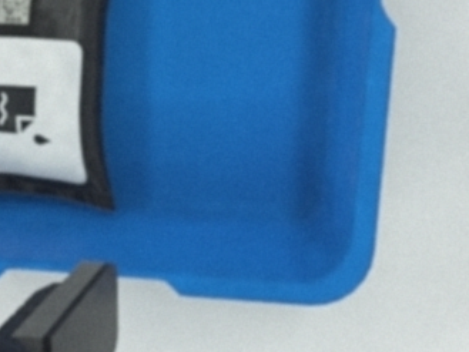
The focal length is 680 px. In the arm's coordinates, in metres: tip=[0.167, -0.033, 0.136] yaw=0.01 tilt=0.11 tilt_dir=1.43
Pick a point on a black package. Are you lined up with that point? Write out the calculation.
Black package: pixel (0, 124)
Where the gripper would land: (307, 179)
Error right in the image ≈ -0.144 m
Error up in the image ≈ 0.022 m
Image right, in the arm's axes = (cos(yaw), sin(yaw)) = (cos(0.01), sin(0.01)) = (1.000, 0.010)
Image up, in the arm's axes = (-sin(yaw), cos(yaw)) = (-0.010, 1.000)
Move = error right · image right + error up · image up = -0.144 · (1.000, 0.010) + 0.022 · (-0.010, 1.000) = (-0.144, 0.021) m
Target = tip + move = (0.167, -0.033) + (-0.144, 0.021) = (0.023, -0.012) m
Distance to move = √((-0.144)² + 0.021²) = 0.146 m
Lined up (within 0.02 m)? 0.146 ≥ 0.02, so no
